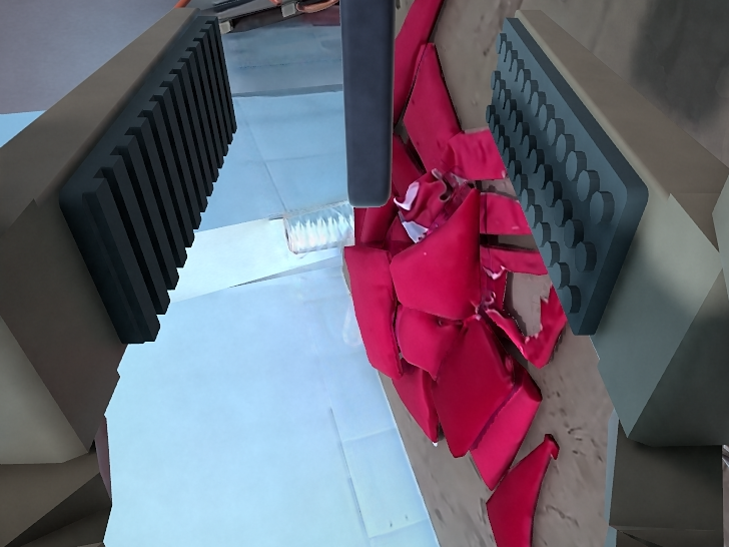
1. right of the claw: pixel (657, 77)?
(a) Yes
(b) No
a
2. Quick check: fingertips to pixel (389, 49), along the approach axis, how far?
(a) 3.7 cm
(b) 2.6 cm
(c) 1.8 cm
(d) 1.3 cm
a
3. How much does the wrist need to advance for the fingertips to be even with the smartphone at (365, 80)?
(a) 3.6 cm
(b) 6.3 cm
a
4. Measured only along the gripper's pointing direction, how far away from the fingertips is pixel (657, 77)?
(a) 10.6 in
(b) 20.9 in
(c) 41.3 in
a
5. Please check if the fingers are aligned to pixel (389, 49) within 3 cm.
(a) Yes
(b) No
a
